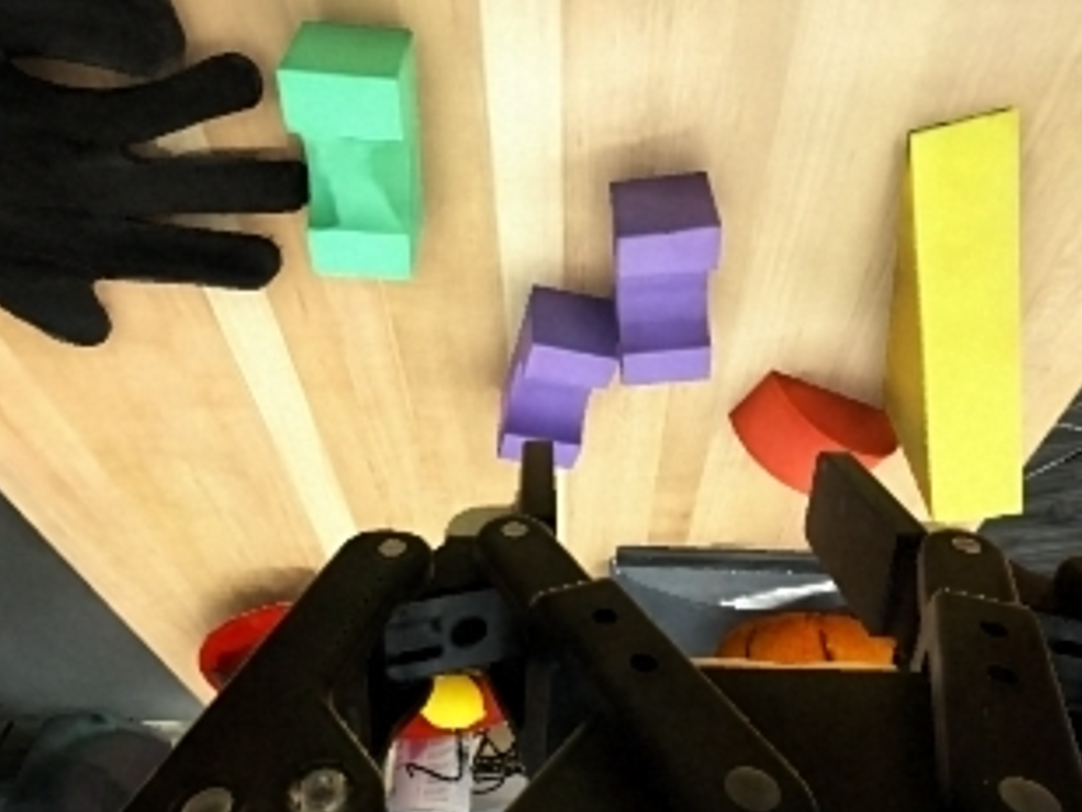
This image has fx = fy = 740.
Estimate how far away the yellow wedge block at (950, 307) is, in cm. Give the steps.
Actual span ≈ 16.4 cm
Opposite edges: (949, 123), (953, 521)
Span in pixels = √((953 - 949)² + (521 - 123)²) = 398 px
Depth = focal length · actual span / span in pixels = 740 · 16.4 / 398 = 30.5 cm
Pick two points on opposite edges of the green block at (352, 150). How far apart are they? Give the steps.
Actual span ≈ 3.9 cm
Opposite edges: (305, 153), (419, 146)
Span in pixels = √((419 - 305)² + (153 - 146)²) = 114 px
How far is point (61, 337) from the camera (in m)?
0.34
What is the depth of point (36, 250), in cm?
29.5
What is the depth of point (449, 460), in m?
0.42
